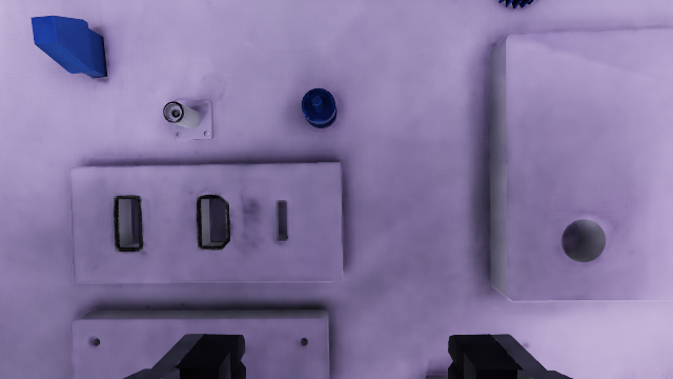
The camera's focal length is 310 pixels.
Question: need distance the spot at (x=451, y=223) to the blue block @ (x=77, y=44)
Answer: 169 millimeters

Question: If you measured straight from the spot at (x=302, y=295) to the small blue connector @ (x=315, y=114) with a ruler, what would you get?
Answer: 79 millimeters

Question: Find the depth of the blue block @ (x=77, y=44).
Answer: 123 millimeters

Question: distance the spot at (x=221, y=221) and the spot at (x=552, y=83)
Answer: 149 millimeters

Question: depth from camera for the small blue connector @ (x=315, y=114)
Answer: 125 millimeters

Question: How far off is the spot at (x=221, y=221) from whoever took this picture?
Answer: 144 millimeters

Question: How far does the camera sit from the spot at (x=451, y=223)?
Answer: 138 millimeters

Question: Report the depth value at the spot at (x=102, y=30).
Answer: 141 millimeters

